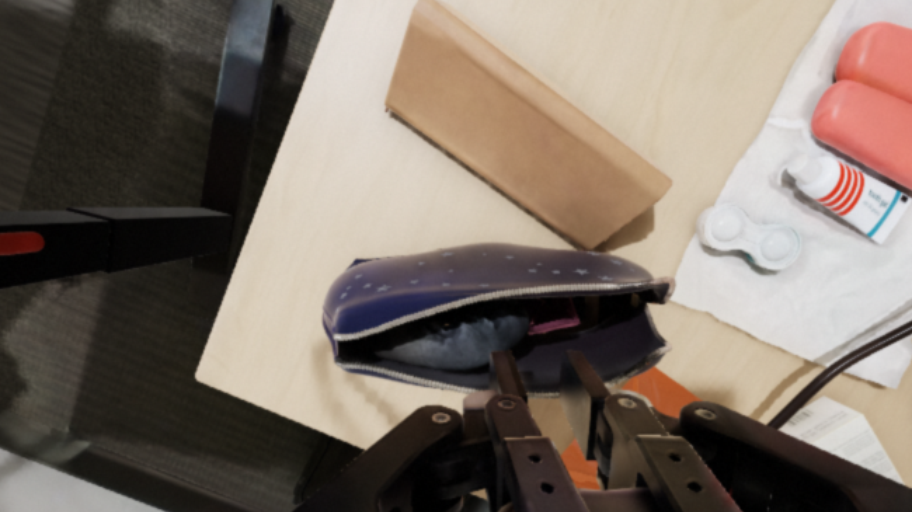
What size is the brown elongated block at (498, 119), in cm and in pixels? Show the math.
Physical size: about 15.9 cm
Edges: (401, 46), (632, 219)
Size in the image = sqrt((632 - 401)^2 + (219 - 46)^2) = 289 px
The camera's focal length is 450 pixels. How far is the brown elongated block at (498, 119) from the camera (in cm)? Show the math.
Depth = focal length * physical size / size in the image = 450 * 15.9 / 289 = 24.8 cm
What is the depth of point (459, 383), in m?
0.219
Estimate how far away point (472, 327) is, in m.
0.220
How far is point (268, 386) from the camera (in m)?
0.325
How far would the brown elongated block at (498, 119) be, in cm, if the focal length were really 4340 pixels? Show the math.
Depth = focal length * physical size / size in the image = 4340 * 15.9 / 289 = 238.8 cm
